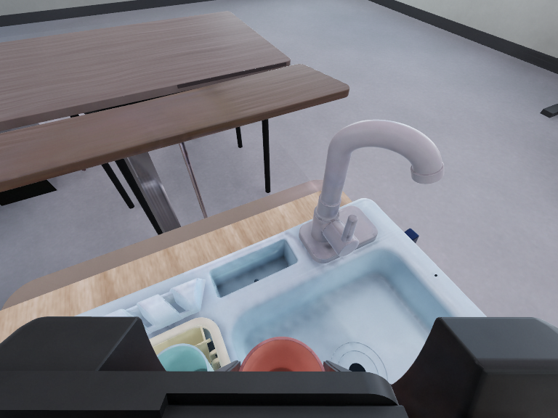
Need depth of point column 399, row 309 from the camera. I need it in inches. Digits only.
12.9
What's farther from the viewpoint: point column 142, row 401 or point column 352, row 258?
point column 352, row 258
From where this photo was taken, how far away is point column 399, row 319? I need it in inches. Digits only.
12.6
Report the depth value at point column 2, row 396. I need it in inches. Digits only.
1.3
